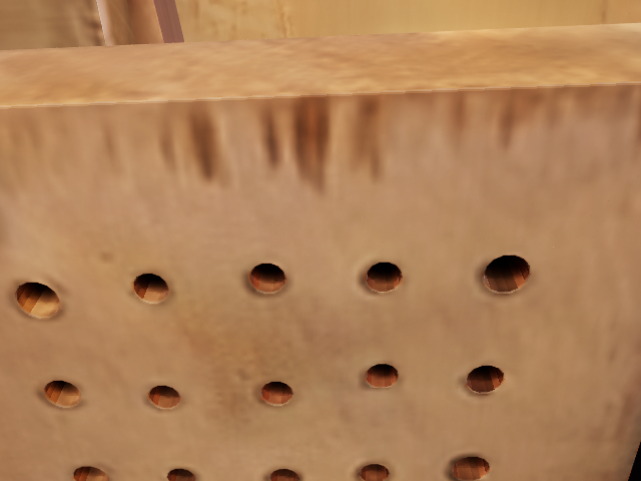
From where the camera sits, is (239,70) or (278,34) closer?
(239,70)

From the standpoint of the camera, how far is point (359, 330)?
69 millimetres

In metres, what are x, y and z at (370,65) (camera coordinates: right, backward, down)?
(0.005, -0.061, -0.016)

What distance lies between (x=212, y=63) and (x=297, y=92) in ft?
0.042

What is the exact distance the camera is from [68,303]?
6.7 cm

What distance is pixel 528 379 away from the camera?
7.2cm

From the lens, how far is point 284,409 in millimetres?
75

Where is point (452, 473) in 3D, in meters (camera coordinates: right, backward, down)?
(0.016, -0.081, 0.028)

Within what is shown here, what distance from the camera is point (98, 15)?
0.106 metres

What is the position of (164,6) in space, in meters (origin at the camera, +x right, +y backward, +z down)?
(-0.031, -0.131, -0.047)

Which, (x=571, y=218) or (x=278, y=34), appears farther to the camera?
(x=278, y=34)

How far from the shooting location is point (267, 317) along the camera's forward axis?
0.068m

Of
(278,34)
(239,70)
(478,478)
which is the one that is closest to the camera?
(239,70)

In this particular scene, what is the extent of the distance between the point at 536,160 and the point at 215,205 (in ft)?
0.096

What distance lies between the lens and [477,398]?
0.074 meters

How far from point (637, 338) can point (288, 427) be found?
1.54 inches

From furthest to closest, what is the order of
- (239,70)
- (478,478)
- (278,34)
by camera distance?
(278,34) → (478,478) → (239,70)

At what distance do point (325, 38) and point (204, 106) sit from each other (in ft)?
0.066

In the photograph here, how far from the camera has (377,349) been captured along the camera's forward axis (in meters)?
0.070

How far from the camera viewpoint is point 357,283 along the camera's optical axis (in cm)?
6.6

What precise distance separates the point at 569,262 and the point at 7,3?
0.094m

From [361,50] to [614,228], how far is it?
3.0cm

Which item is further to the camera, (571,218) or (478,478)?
(478,478)
